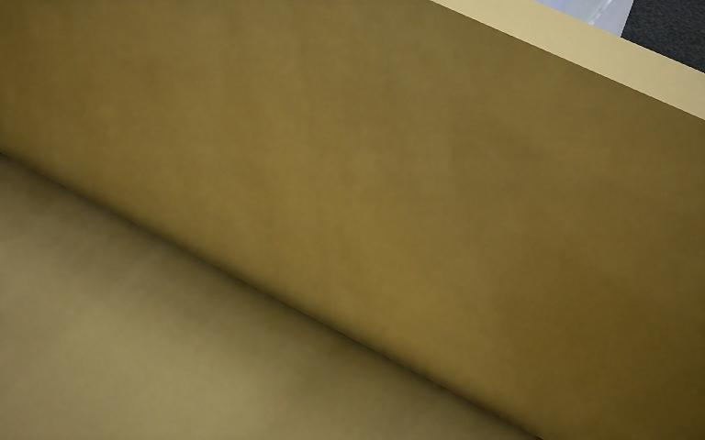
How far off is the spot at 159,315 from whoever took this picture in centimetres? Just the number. 28.0
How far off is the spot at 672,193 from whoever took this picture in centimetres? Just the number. 21.6
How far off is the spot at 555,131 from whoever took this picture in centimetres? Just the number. 22.0
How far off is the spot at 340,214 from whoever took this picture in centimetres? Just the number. 26.2
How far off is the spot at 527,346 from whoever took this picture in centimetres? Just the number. 25.6
